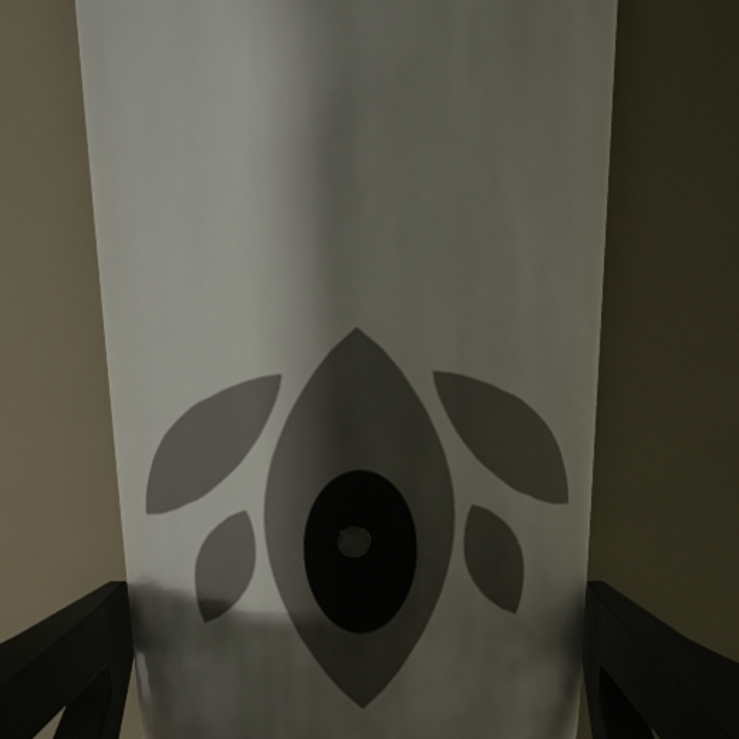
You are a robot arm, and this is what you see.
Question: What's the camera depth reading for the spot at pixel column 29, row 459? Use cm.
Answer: 22.3

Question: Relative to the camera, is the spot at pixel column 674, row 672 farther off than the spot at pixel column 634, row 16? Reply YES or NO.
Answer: NO.

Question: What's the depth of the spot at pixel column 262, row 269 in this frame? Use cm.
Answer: 13.3

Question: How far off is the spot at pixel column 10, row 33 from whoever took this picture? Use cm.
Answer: 19.2

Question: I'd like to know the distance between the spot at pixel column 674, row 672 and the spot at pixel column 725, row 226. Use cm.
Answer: 10.6

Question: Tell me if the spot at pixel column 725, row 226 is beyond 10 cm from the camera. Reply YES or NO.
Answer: YES.

